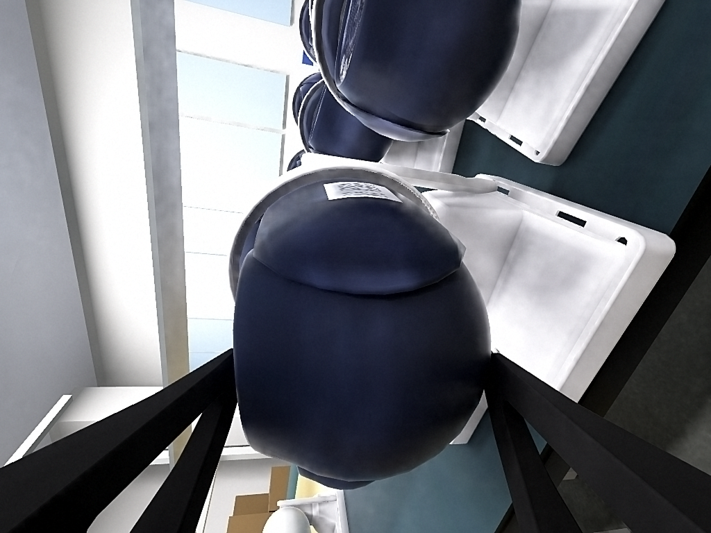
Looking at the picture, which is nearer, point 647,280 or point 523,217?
point 647,280

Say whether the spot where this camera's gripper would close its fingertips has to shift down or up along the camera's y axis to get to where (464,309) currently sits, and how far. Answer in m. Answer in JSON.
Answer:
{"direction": "up", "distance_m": 0.022}

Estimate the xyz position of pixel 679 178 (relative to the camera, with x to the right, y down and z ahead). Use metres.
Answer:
(0.168, -0.046, 0.163)

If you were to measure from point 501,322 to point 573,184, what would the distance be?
0.114 meters

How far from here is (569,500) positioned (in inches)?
40.92

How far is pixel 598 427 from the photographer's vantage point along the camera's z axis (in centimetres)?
6.4

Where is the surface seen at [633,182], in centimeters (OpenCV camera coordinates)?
(16.3, -4.9, 18.5)

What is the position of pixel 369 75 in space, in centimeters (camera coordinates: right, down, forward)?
(0.7, -9.0, 14.9)

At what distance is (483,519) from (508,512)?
4.0cm

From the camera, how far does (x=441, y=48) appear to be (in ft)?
0.439

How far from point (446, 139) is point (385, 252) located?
340 millimetres

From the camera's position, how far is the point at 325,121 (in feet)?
1.010

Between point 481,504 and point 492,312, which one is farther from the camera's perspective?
point 481,504

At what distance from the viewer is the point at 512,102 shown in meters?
0.257

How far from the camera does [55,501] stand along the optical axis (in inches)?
1.84

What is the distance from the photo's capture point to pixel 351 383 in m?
0.076

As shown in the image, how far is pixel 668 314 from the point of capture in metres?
0.186

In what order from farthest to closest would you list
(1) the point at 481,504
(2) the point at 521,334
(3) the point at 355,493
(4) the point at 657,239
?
(3) the point at 355,493, (1) the point at 481,504, (2) the point at 521,334, (4) the point at 657,239

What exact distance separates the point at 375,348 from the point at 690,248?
0.646 feet

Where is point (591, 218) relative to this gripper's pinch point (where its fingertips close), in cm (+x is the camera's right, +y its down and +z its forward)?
(11.3, -5.8, 4.4)

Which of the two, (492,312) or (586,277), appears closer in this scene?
(586,277)

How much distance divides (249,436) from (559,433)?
0.080 metres

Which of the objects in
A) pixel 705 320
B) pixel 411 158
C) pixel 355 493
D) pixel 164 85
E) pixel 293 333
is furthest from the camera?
pixel 705 320

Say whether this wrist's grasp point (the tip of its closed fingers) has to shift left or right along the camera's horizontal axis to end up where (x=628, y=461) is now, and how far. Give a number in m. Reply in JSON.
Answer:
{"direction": "right", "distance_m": 0.045}

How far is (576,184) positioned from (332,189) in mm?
196

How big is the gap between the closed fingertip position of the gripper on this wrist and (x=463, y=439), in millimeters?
265

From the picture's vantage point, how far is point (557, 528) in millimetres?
77
